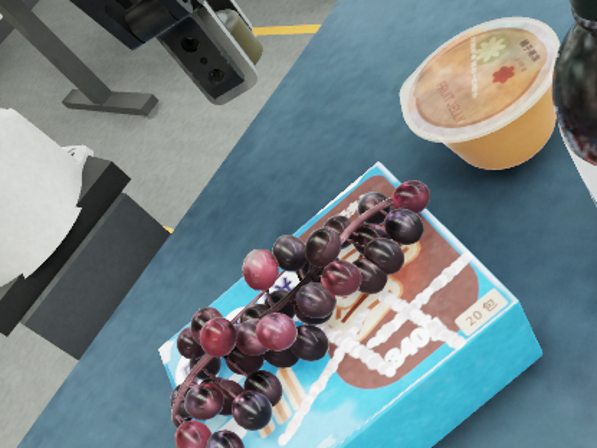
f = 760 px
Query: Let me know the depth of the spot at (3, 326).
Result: Approx. 64.0 centimetres
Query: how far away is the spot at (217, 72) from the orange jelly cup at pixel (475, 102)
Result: Approx. 16.5 centimetres
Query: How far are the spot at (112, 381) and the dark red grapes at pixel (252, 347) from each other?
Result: Approx. 21.1 centimetres
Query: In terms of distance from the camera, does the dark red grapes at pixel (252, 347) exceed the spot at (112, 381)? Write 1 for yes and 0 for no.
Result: 0
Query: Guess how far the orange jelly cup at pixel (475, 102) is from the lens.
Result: Approx. 40.0 centimetres
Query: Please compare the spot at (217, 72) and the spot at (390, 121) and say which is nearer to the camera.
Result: The spot at (217, 72)
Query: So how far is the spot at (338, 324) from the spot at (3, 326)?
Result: Approx. 38.2 centimetres
